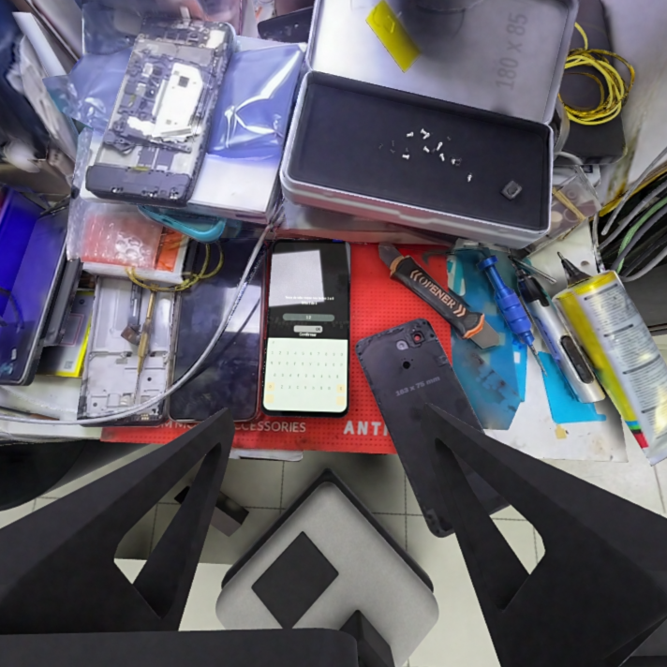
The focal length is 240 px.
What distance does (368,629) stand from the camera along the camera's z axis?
606 mm

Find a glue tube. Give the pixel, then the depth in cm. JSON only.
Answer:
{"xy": [634, 392], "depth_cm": 19.0}

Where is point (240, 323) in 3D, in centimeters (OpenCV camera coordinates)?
(-8.4, -0.9, 21.2)

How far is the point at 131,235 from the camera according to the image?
0.198 m

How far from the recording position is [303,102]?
0.183 meters

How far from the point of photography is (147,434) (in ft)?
0.653

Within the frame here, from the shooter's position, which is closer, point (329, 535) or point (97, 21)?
point (97, 21)

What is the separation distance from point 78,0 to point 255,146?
0.184 meters

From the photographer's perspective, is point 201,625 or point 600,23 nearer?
point 600,23

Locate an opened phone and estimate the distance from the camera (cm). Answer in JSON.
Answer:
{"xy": [170, 138], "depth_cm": 17.2}

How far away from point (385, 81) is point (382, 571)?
3.240ft

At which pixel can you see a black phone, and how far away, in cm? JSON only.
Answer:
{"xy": [318, 379], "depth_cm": 20.4}

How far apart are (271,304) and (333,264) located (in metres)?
0.068

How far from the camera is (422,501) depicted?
18.9 cm

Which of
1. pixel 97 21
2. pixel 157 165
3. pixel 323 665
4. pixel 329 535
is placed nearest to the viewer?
pixel 323 665

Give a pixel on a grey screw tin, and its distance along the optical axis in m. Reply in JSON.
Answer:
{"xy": [483, 62], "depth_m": 0.201}

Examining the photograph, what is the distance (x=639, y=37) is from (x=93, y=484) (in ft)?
1.498

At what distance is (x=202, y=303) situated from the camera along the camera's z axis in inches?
8.45

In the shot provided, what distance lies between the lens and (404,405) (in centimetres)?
20.3

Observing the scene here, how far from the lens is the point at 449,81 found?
198 millimetres

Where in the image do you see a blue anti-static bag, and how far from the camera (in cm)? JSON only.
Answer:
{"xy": [264, 111], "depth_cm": 17.5}

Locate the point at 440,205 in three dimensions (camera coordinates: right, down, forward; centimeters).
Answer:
(7.9, -9.5, 18.3)
